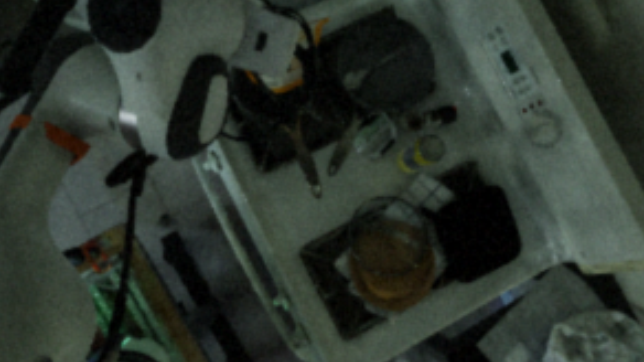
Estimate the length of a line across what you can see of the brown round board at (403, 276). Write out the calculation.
Actual span ~ 17.5 cm
Edges: (353, 284), (436, 272)
Apparent span = sqrt((436 - 353)**2 + (284 - 272)**2) = 84 px
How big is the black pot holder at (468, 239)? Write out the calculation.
Actual span ~ 17.4 cm
Edges: (461, 196), (489, 273)
Apparent span = sqrt((489 - 461)**2 + (273 - 196)**2) = 82 px
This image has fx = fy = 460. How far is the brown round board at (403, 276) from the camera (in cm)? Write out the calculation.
Distance from the camera = focal length * actual span / apparent span = 460 * 17.5 / 84 = 95.8 cm
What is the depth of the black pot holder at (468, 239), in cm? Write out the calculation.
Distance from the camera = focal length * actual span / apparent span = 460 * 17.4 / 82 = 97.6 cm
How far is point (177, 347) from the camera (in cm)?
108.3
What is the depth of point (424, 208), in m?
0.93
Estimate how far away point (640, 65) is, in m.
0.87
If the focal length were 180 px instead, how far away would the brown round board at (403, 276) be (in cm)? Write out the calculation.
Distance from the camera = focal length * actual span / apparent span = 180 * 17.5 / 84 = 37.5 cm
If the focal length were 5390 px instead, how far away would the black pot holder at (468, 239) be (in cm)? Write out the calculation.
Distance from the camera = focal length * actual span / apparent span = 5390 * 17.4 / 82 = 1143.7 cm
